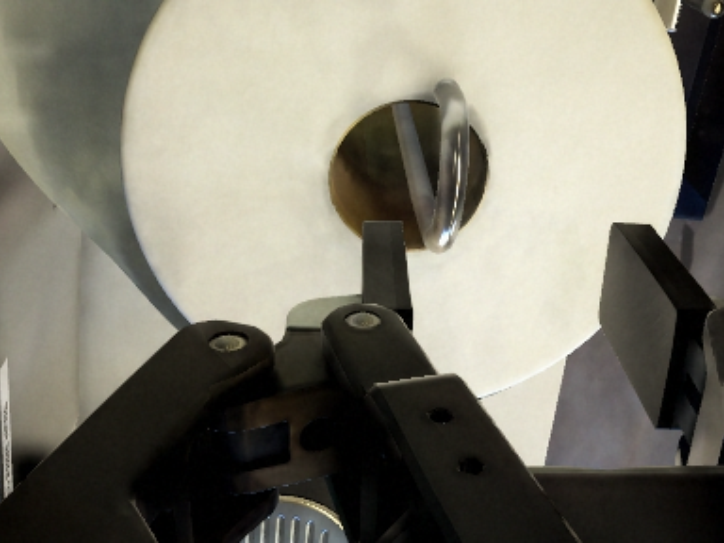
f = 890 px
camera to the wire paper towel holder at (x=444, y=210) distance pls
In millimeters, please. about 199 millimeters
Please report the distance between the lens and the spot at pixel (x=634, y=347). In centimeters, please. about 15.3 centimeters
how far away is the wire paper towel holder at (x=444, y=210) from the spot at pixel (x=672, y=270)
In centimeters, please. about 6.3 centimeters
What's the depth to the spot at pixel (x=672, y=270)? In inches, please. about 5.8 inches
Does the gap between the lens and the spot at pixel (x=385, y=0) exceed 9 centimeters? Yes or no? yes
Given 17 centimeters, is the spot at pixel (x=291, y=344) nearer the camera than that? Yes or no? yes
